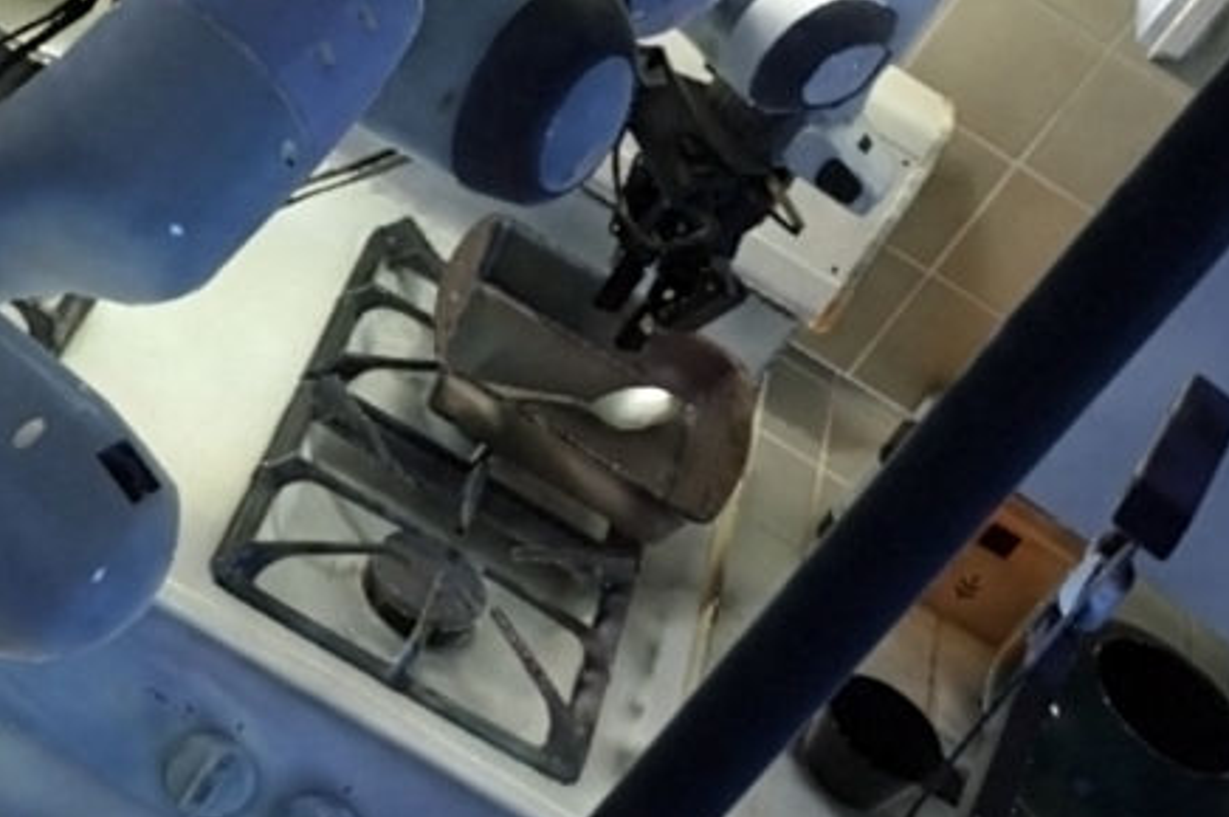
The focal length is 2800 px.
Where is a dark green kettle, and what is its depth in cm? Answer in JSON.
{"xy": [1117, 747], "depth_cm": 184.8}
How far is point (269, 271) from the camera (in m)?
1.91
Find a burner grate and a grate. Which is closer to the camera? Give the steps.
Burner grate: at (573, 742), depth: about 167.9 cm
Grate: at (424, 260), depth: about 200.9 cm
Depths: 167.9 < 200.9
Answer: burner grate
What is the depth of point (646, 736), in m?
1.75
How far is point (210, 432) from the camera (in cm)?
175.1
